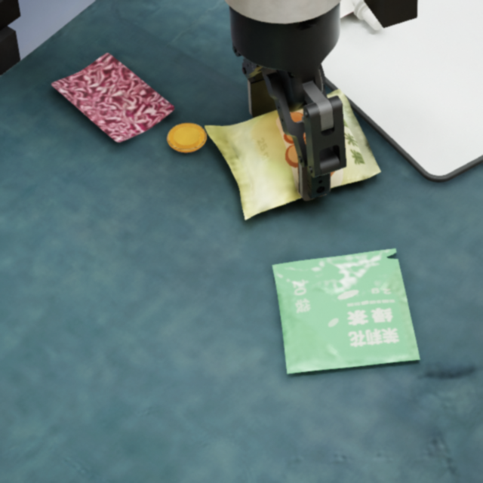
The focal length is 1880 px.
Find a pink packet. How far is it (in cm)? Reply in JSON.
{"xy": [128, 114], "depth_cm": 142.4}
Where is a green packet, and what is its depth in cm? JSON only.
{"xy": [354, 322], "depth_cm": 127.2}
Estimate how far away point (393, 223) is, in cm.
134.0
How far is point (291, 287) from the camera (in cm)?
129.7
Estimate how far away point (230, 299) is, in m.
1.298
